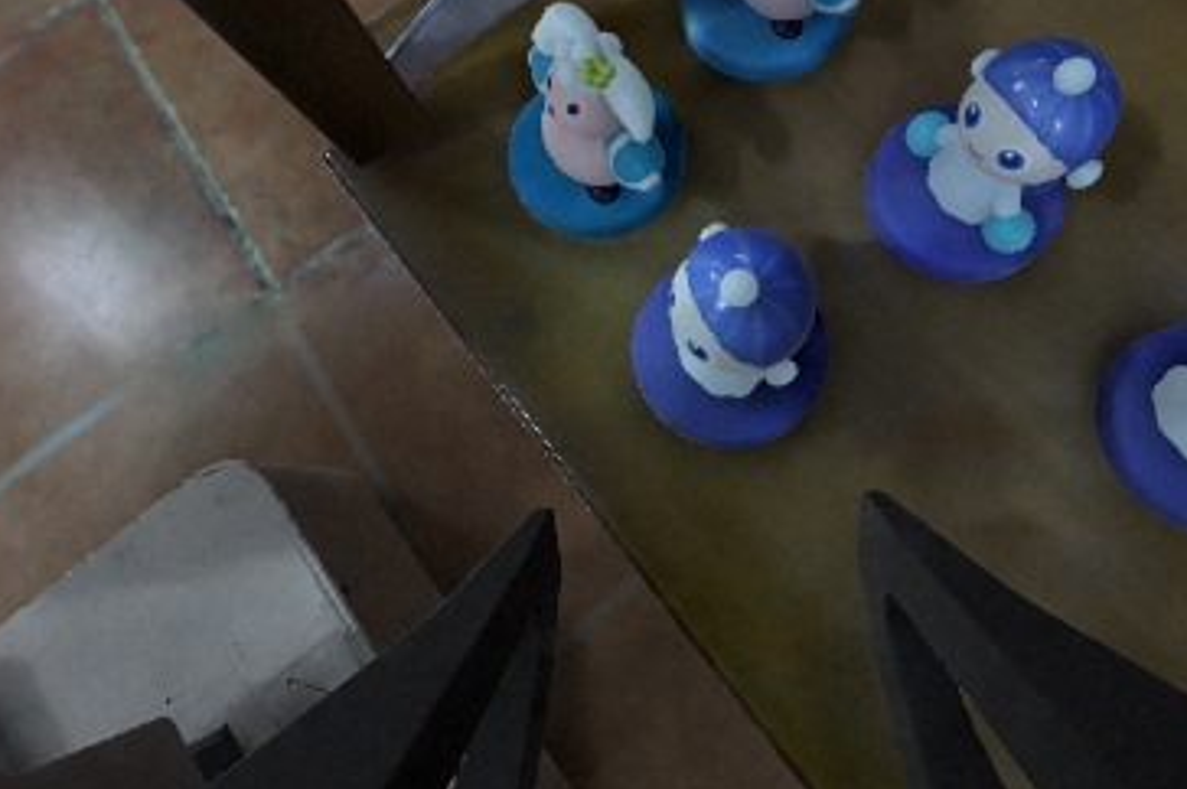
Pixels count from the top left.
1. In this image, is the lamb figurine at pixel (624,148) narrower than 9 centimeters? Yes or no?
yes
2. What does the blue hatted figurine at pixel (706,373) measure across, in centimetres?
The span of the blue hatted figurine at pixel (706,373) from edge to edge is 4.4 centimeters.
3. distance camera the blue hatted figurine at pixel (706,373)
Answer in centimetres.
The camera is separated from the blue hatted figurine at pixel (706,373) by 14.7 centimeters.
